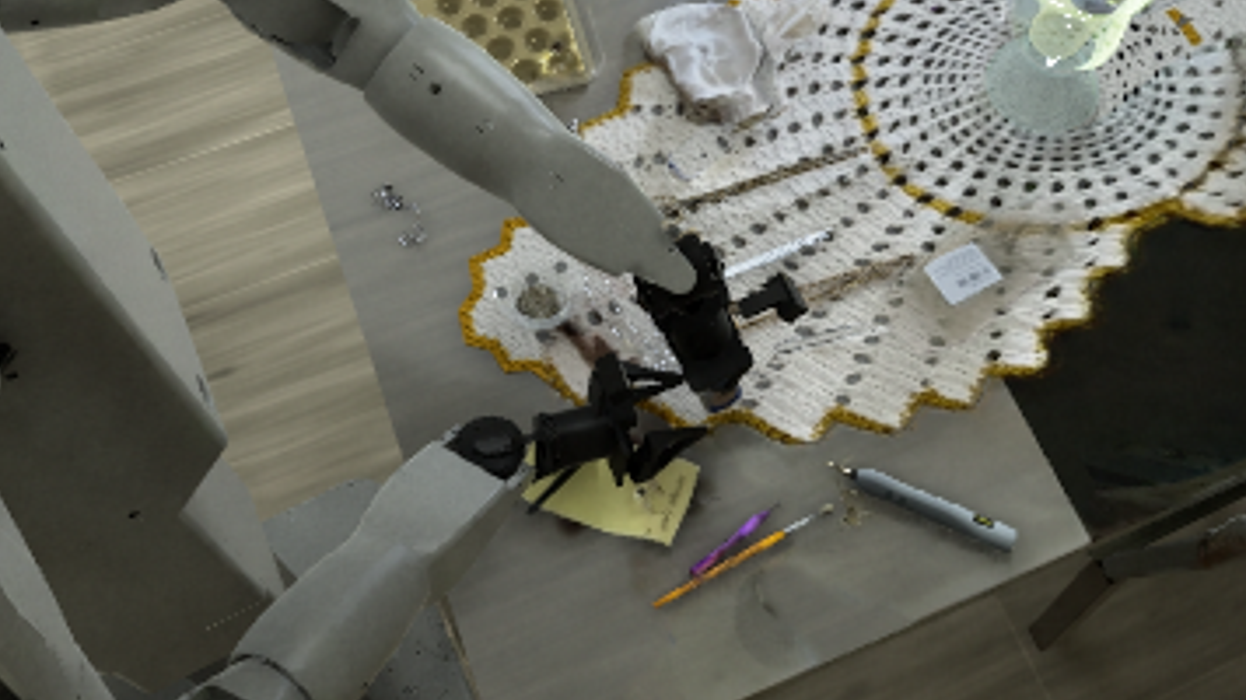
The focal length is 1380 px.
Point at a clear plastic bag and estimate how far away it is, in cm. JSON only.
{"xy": [985, 260], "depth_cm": 160.2}
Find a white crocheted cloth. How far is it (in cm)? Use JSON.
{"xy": [827, 365], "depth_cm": 153.2}
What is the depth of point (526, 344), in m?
1.534
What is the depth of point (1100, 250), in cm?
161.9
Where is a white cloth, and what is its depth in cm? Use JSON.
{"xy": [719, 61], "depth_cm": 171.1}
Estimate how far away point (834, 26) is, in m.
1.779
